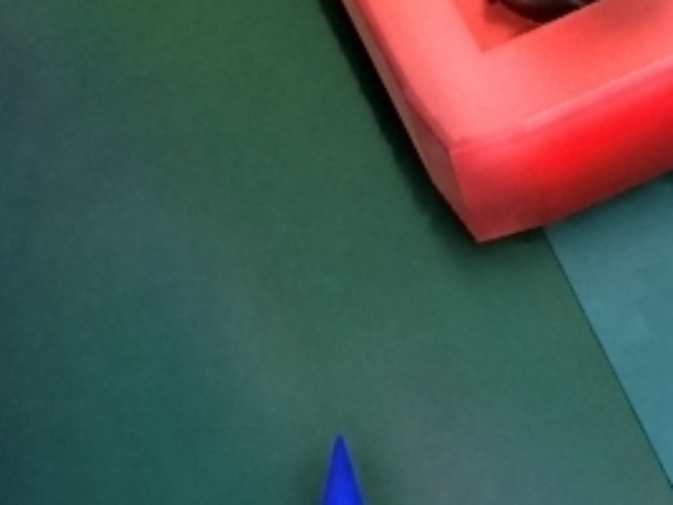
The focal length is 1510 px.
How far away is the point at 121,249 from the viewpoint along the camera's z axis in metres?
0.343

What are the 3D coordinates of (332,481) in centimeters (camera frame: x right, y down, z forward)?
(-0.1, 4.3, 28.1)

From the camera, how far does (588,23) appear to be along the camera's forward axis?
299 mm

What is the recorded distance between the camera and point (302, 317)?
0.316 metres

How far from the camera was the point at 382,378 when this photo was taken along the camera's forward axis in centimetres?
30.2

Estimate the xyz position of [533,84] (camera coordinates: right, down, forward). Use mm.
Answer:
(37, -32, 294)

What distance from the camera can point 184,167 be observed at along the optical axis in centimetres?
35.3

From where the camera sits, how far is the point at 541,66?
0.971 ft

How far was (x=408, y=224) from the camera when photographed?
0.324m

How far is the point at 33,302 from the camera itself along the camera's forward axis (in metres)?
0.341

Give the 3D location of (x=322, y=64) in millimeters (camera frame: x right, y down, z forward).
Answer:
(-3, -44, 361)

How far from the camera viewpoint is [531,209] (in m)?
0.305
